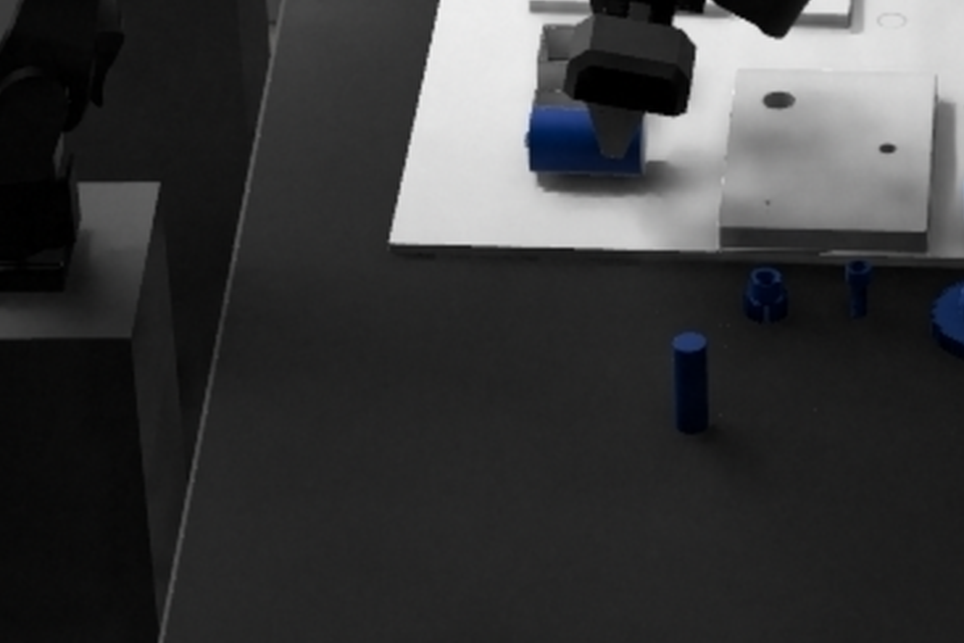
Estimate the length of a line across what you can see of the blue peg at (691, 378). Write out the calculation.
Physical span ≈ 5.2 cm
Opposite edges: (691, 332), (691, 434)
Span in pixels = 434 − 332 = 102 px
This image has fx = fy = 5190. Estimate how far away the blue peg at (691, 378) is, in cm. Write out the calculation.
Depth = focal length × physical span / span in pixels = 5190 × 5.2 / 102 = 264.6 cm
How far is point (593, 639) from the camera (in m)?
2.37
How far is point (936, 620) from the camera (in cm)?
237.4
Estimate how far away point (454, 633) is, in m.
2.37
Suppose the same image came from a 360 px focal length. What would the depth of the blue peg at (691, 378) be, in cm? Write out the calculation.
Depth = focal length × physical span / span in pixels = 360 × 5.2 / 102 = 18.4 cm
